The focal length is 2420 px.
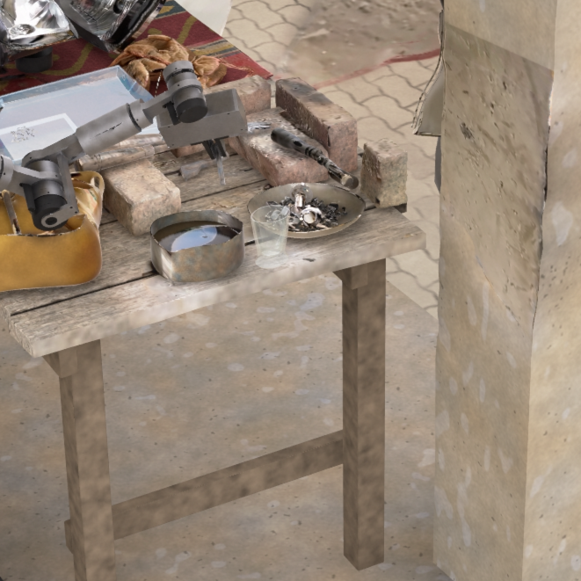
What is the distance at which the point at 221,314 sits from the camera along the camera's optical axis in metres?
5.537

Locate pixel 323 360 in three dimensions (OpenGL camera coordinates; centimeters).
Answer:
(7.4, -15.6, -536.6)

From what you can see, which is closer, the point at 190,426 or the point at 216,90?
the point at 216,90

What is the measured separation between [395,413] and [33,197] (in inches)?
57.53

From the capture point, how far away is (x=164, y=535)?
4.835m

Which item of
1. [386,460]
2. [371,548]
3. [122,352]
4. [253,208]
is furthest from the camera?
[122,352]

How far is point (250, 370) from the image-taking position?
5338 millimetres

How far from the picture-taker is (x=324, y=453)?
462.1cm

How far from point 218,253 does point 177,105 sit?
31.7 cm

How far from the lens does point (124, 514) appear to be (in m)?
4.446

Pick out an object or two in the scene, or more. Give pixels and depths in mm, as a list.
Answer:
- headlight (16, 11): 4892 mm
- round metal pot (203, 259): 4129 mm
- small brick (386, 158): 4304 mm

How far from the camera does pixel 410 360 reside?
5.361 metres

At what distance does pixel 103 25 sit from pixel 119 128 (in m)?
1.042

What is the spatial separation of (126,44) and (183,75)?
943mm

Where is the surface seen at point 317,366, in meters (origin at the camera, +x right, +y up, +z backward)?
(0.060, -0.169, -5.346)

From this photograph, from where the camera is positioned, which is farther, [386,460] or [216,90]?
[386,460]

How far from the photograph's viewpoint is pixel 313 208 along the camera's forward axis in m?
4.277

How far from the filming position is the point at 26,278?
13.505 feet
